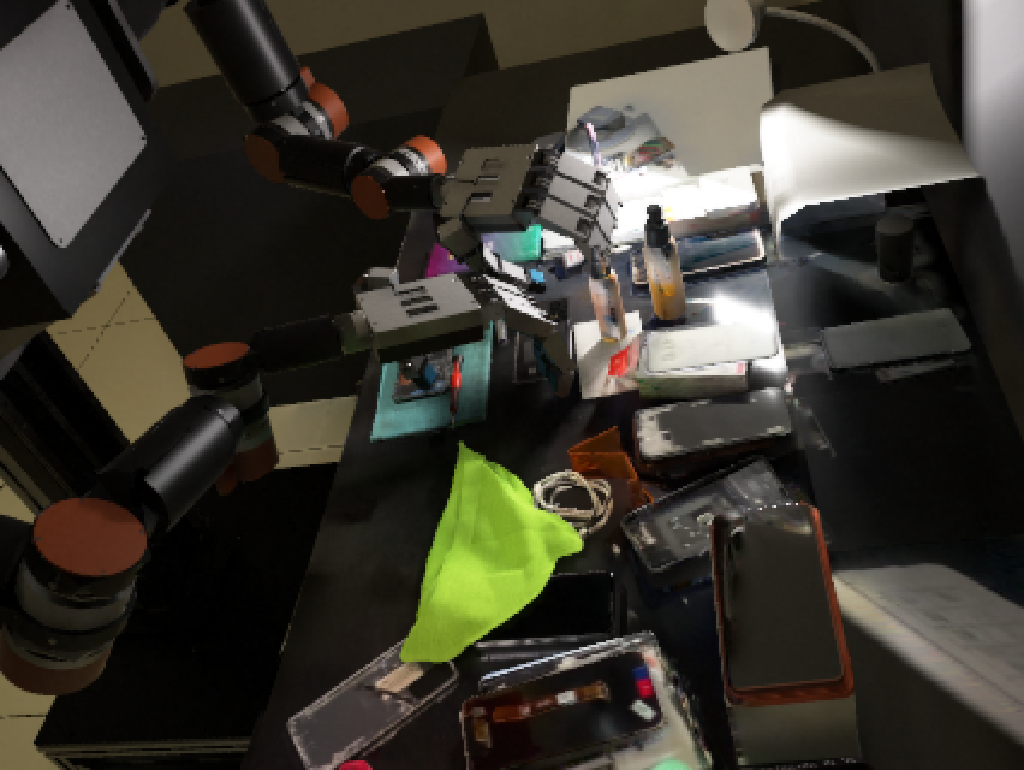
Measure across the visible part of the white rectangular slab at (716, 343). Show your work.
True size ≈ 19.5 cm
Edges: (610, 359), (778, 335)
Apparent size = √((778 - 610)² + (359 - 335)²) = 170 px
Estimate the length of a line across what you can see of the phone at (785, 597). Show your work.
True size ≈ 8.0 cm
Edges: (721, 604), (828, 593)
Apparent size = √((828 - 721)² + (604 - 593)²) = 108 px
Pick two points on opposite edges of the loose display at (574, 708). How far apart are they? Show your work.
True size ≈ 15.9 cm
Edges: (466, 738), (653, 687)
Apparent size = √((653 - 466)² + (738 - 687)²) = 194 px
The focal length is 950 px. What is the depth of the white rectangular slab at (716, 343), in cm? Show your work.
Depth = focal length · true size / apparent size = 950 · 19.5 / 170 = 109.0 cm
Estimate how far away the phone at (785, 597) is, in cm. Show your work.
Depth = focal length · true size / apparent size = 950 · 8.0 / 108 = 70.4 cm
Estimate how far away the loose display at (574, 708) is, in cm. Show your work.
Depth = focal length · true size / apparent size = 950 · 15.9 / 194 = 77.9 cm
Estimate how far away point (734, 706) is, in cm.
67.9
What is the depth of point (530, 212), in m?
1.097
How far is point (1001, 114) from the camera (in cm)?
82.6
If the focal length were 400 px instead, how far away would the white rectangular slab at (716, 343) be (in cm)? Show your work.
Depth = focal length · true size / apparent size = 400 · 19.5 / 170 = 45.9 cm
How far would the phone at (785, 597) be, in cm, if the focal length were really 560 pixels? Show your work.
Depth = focal length · true size / apparent size = 560 · 8.0 / 108 = 41.5 cm
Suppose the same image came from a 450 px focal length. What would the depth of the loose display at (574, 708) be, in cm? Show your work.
Depth = focal length · true size / apparent size = 450 · 15.9 / 194 = 36.9 cm
